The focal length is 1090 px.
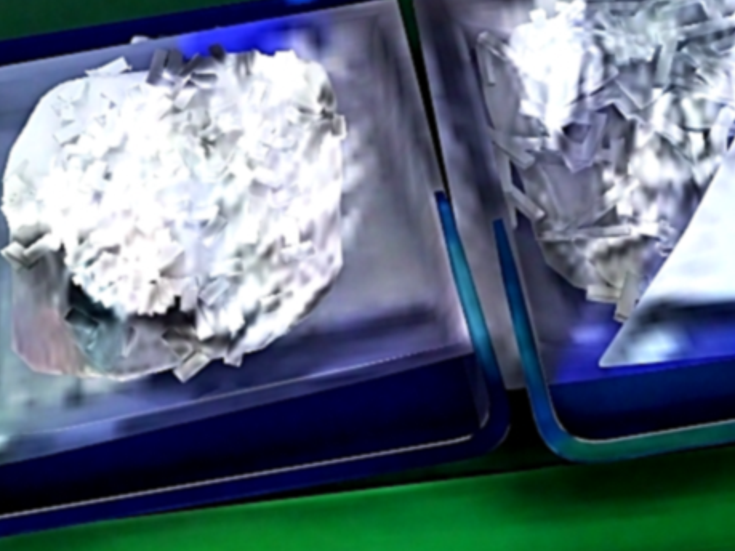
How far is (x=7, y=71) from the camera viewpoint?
0.606 metres

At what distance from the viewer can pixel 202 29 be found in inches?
24.79

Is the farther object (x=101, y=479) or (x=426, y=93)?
(x=426, y=93)

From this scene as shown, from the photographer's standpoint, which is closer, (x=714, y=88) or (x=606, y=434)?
(x=606, y=434)

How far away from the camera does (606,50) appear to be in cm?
59.6

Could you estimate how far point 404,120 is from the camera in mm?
575

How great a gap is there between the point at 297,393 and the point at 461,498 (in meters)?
0.087

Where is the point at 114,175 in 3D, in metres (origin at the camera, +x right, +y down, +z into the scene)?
(-0.132, -0.052, 0.564)

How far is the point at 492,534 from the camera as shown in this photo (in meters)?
0.475

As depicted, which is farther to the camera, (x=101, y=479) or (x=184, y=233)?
(x=184, y=233)

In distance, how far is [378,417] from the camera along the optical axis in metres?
0.511

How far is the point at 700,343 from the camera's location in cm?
48.0

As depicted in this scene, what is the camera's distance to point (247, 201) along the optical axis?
55.1 cm

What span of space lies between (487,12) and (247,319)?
0.761ft

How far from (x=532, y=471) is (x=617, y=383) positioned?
6.2 cm

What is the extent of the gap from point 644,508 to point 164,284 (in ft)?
0.796

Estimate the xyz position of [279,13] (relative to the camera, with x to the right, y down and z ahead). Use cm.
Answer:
(-5.1, -15.2, 62.9)
